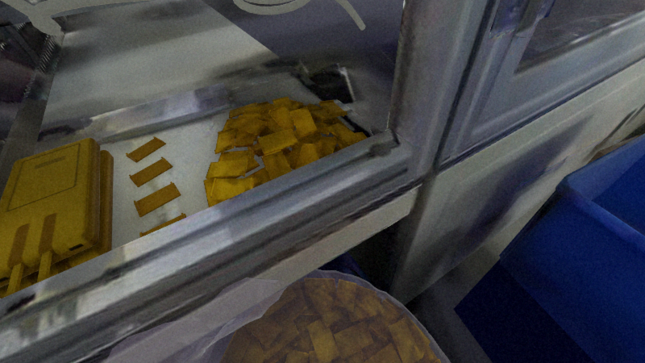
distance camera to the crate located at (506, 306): 54.3 centimetres
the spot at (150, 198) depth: 25.8 centimetres
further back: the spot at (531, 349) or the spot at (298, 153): The spot at (531, 349)
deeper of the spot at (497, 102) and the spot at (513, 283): The spot at (513, 283)
